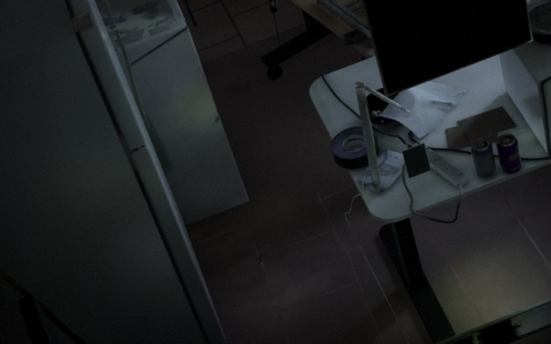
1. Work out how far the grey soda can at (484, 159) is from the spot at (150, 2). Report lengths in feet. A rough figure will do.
5
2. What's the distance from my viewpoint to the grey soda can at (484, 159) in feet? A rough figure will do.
14
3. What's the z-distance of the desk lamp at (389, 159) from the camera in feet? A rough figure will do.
15
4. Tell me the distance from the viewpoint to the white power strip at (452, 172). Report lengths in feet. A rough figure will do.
15
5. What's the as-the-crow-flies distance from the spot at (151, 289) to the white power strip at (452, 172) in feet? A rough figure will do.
4
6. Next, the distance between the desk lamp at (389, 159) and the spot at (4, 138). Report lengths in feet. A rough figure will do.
4
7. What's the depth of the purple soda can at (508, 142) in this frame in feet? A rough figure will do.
14
